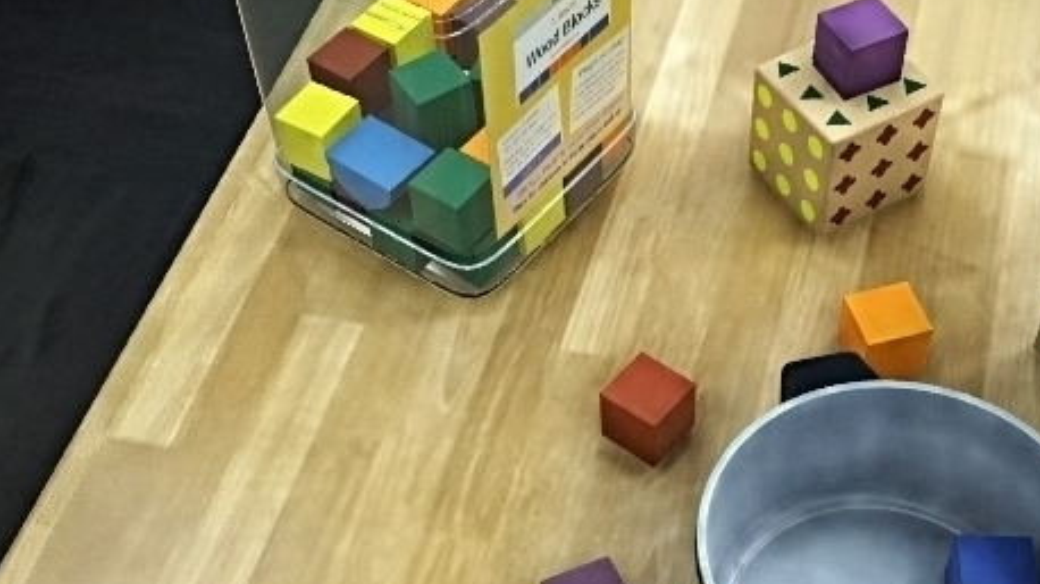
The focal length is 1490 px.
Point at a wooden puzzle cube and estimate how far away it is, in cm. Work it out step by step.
Location: (857, 160)
Edges: (751, 127), (930, 158)
Apparent span = √((930 − 751)² + (158 − 127)²) = 182 px
Actual span ≈ 7.4 cm
Depth = focal length × actual span ÷ apparent span = 1490 × 7.4 ÷ 182 = 60.6 cm
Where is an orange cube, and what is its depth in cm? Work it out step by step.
Location: (895, 335)
Edges: (840, 344), (928, 323)
Apparent span = √((928 − 840)² + (344 − 323)²) = 90 px
Actual span ≈ 3.5 cm
Depth = focal length × actual span ÷ apparent span = 1490 × 3.5 ÷ 90 = 57.9 cm
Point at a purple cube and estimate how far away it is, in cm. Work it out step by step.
Location: (873, 37)
Edges: (813, 63), (908, 29)
Apparent span = √((908 − 813)² + (63 − 29)²) = 101 px
Actual span ≈ 4.1 cm
Depth = focal length × actual span ÷ apparent span = 1490 × 4.1 ÷ 101 = 60.5 cm
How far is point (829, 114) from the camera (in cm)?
58.1
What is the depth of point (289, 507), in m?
0.559
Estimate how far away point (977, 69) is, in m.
0.668
